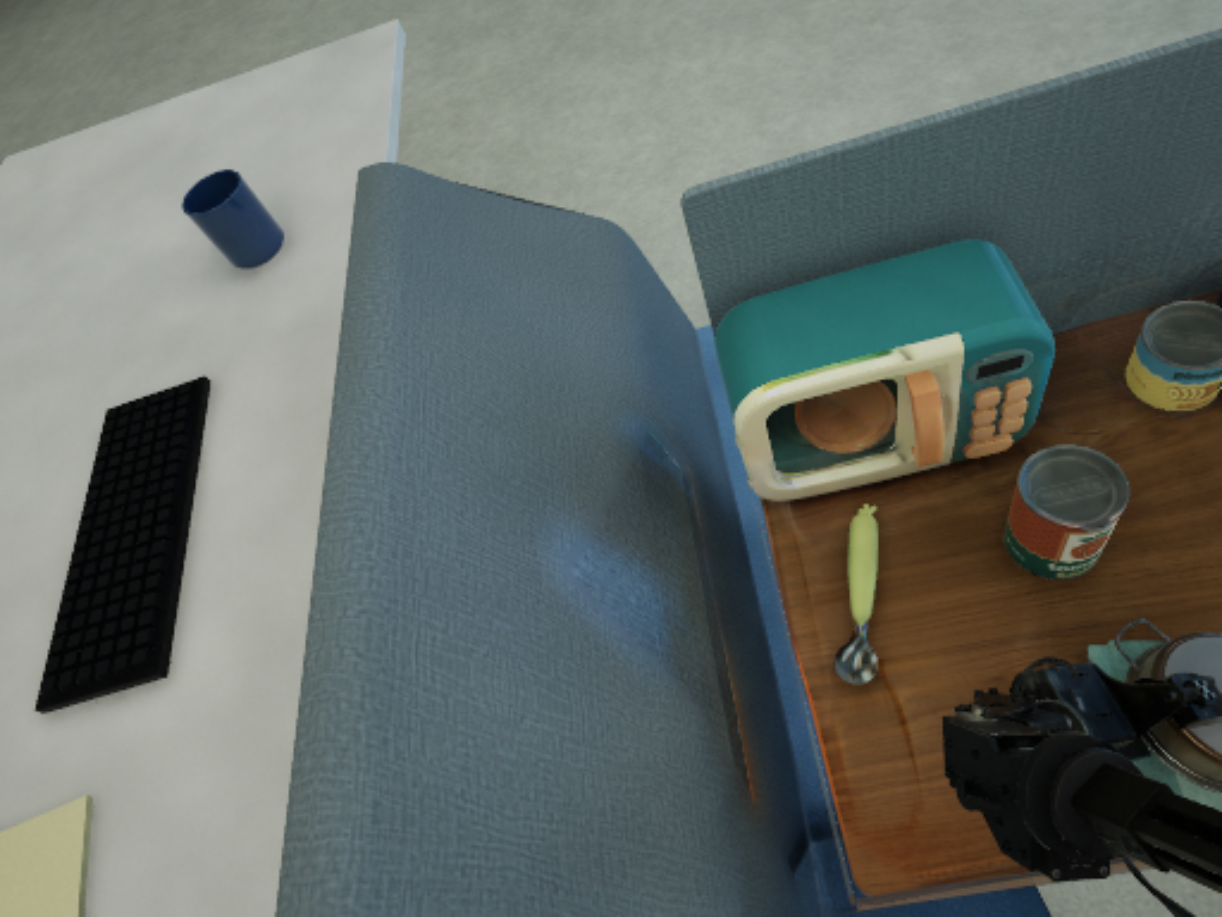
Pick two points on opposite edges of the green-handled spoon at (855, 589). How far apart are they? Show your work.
Physical size ≈ 13.5 cm
Endpoints: (855, 516), (855, 685)
Size in the image = 685 - 516 = 169 px
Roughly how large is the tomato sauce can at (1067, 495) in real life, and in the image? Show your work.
Physical size ≈ 10.2 cm
Endpoints: (1028, 570), (1093, 449)
Size in the image = sqrt((1093 - 1028)^2 + (570 - 449)^2) = 137 px
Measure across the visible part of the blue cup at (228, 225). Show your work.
Physical size ≈ 8.0 cm
Endpoints: (210, 242), (259, 198)
Size in the image = sqrt((259 - 210)^2 + (242 - 198)^2) = 66 px
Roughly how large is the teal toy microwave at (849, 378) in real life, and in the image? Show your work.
Physical size ≈ 22.0 cm
Endpoints: (730, 408), (1049, 328)
Size in the image = sqrt((1049 - 730)^2 + (408 - 328)^2) = 329 px
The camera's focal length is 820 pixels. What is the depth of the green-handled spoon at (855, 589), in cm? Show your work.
Distance = focal length * physical size / size in the image = 820 * 13.5 / 169 = 65.5 cm
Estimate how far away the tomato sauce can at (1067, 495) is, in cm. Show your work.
Distance = focal length * physical size / size in the image = 820 * 10.2 / 137 = 61.1 cm
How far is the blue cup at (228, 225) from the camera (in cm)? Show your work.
Distance = focal length * physical size / size in the image = 820 * 8.0 / 66 = 99.4 cm
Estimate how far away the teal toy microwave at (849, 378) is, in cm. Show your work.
Distance = focal length * physical size / size in the image = 820 * 22.0 / 329 = 54.8 cm
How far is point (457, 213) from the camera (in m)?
0.842
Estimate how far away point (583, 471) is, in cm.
71.0
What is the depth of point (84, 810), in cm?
67.9
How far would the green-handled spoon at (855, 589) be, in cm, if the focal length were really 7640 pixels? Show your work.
Distance = focal length * physical size / size in the image = 7640 * 13.5 / 169 = 610.3 cm
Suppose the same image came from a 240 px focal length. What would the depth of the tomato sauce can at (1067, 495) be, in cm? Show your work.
Distance = focal length * physical size / size in the image = 240 * 10.2 / 137 = 17.9 cm
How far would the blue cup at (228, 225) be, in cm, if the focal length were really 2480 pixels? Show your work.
Distance = focal length * physical size / size in the image = 2480 * 8.0 / 66 = 300.6 cm
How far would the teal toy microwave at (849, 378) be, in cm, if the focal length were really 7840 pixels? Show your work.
Distance = focal length * physical size / size in the image = 7840 * 22.0 / 329 = 524.3 cm
